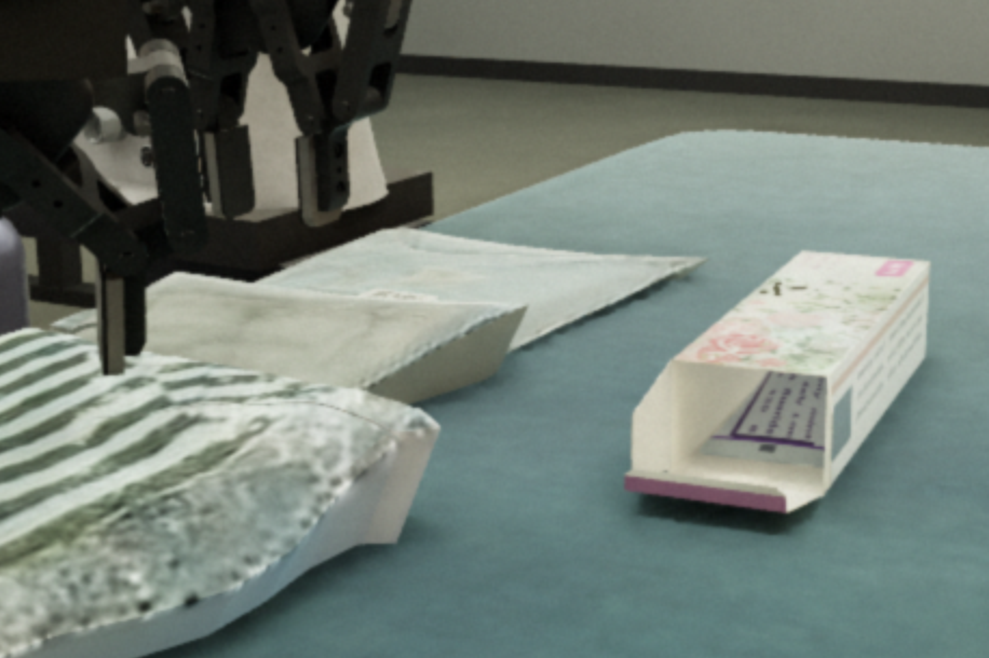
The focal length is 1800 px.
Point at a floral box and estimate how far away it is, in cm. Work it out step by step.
Position in the image: (823, 333)
Endpoints: (710, 327), (863, 439)
Size in the image = √((863 − 710)² + (439 − 327)²) = 190 px
Real size ≈ 7.1 cm
Depth = focal length × real size ÷ size in the image = 1800 × 7.1 ÷ 190 = 67.3 cm
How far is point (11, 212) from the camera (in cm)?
107.7
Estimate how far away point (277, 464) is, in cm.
56.2
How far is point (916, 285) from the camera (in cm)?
76.1
